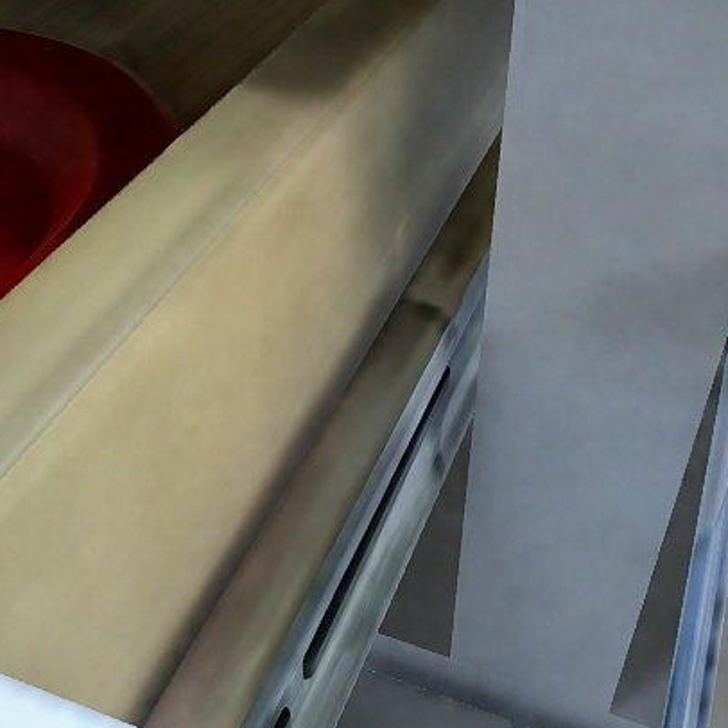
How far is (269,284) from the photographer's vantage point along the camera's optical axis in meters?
0.101

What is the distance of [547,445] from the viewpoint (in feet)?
0.486

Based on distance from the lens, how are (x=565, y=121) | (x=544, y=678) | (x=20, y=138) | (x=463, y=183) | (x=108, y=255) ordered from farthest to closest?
1. (x=20, y=138)
2. (x=544, y=678)
3. (x=463, y=183)
4. (x=565, y=121)
5. (x=108, y=255)

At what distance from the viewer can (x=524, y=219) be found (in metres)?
0.122

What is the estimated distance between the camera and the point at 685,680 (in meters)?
0.131

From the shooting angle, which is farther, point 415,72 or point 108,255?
point 415,72

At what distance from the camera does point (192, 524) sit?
0.100 metres

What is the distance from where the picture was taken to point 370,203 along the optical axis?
0.123 meters

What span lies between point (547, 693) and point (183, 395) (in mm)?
132

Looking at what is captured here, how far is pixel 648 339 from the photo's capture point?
12.7 cm

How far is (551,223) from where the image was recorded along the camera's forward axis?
0.121 metres

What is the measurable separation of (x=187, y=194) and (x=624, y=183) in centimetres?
5.2

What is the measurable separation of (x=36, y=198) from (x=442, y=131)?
96 millimetres

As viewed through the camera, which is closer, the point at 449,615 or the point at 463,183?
the point at 463,183

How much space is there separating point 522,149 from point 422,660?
0.124 meters

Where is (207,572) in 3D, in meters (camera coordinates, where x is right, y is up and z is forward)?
(-0.016, -0.022, 0.107)

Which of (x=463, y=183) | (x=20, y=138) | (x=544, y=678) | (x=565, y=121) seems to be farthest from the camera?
(x=20, y=138)

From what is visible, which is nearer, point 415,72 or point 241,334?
point 241,334

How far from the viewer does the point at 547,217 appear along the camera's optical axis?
12.1cm

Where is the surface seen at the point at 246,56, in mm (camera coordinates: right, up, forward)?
(-33, 85, 270)

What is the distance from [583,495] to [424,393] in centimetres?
3.8

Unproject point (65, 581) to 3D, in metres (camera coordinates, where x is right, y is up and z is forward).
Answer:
(-0.023, -0.017, 0.080)

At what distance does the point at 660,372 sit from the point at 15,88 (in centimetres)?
15.6
